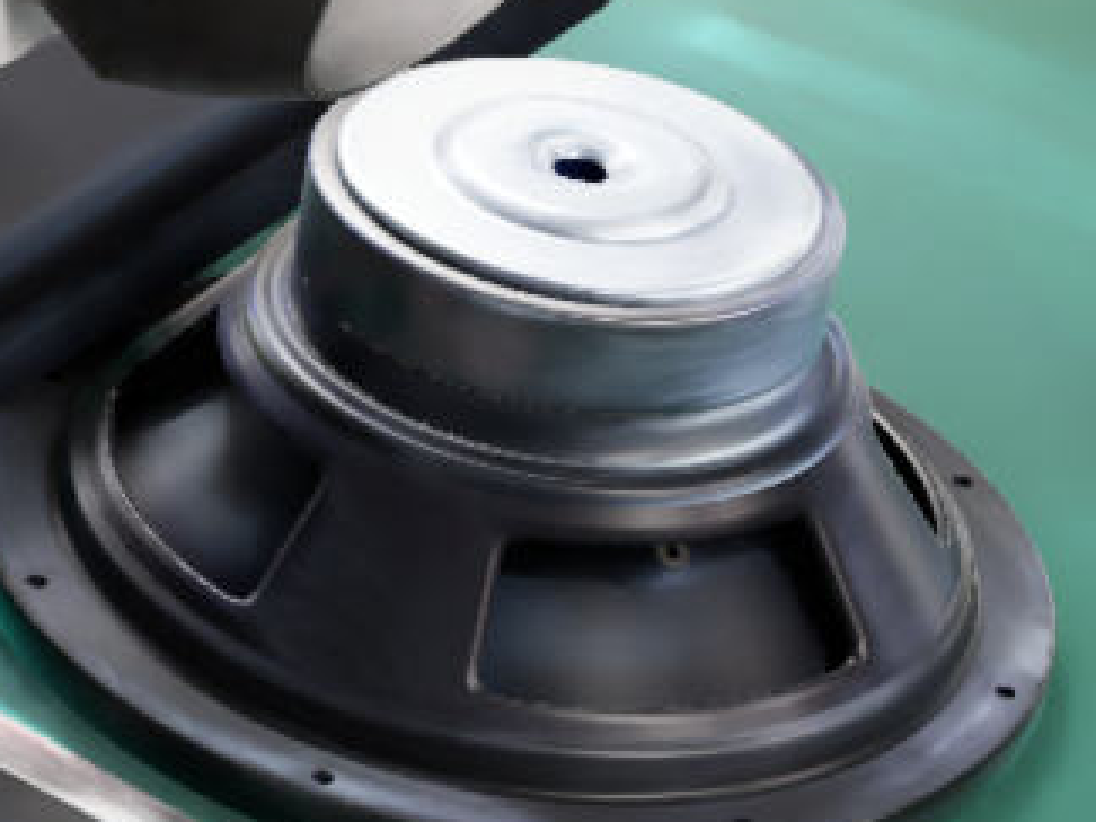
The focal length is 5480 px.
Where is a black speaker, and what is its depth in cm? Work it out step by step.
Position in the image: (708, 546)
Endpoints: (246, 818), (835, 293)
Span in pixels = √((835 − 246)² + (818 − 293)²) = 789 px
True span ≈ 14.4 cm
Depth = focal length × true span / span in pixels = 5480 × 14.4 / 789 = 100.0 cm
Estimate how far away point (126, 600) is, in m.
1.00
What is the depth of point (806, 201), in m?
1.01
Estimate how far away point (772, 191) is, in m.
1.01
